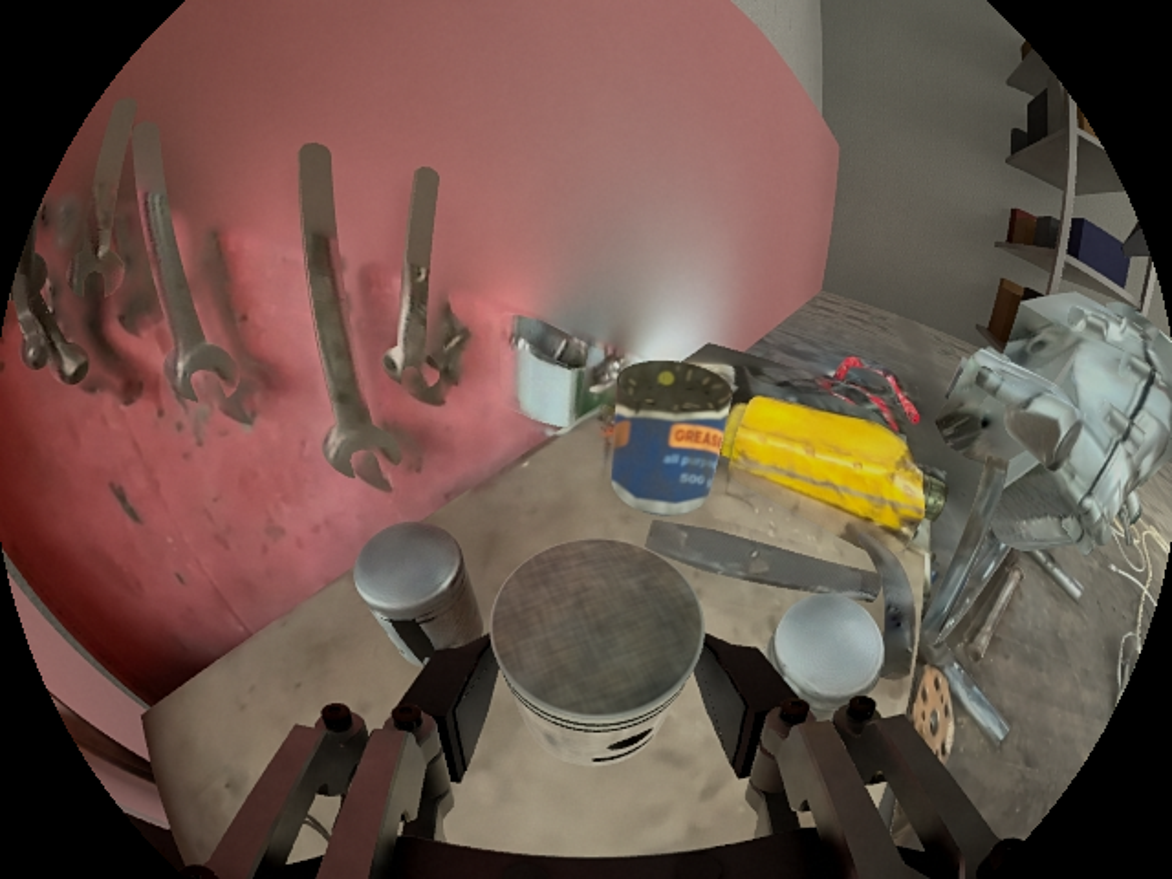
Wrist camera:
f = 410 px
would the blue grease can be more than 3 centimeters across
Yes.
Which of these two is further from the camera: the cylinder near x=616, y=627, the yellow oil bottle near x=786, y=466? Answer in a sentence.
Of the pair the cylinder near x=616, y=627 and the yellow oil bottle near x=786, y=466, the one farther out is the yellow oil bottle.
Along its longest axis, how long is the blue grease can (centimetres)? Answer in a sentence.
The actual length of the blue grease can is close to 12.5 centimeters.
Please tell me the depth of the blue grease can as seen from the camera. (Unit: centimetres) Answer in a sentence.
The z-distance from the camera to the blue grease can is 28.6 centimeters.
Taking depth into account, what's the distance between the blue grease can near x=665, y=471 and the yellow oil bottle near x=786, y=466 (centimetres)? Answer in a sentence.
The distance separating the blue grease can near x=665, y=471 and the yellow oil bottle near x=786, y=466 is roughly 11.4 centimeters.
